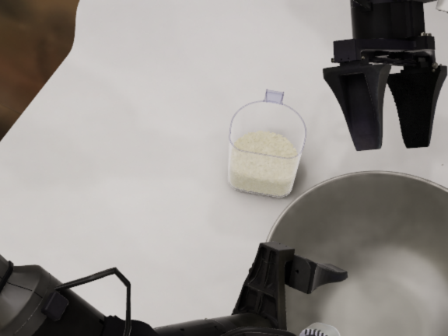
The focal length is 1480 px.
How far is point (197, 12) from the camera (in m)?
1.527
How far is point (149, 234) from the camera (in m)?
1.380
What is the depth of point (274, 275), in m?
1.101
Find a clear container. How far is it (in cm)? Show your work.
Pixel: (257, 171)
Edge pixels: (257, 193), (275, 91)
Size in pixels = sqrt((275 - 257)^2 + (193 - 91)^2) = 104 px
Physical size ≈ 9.9 cm
Depth = focal length * physical size / size in pixels = 1480 * 9.9 / 104 = 140.9 cm
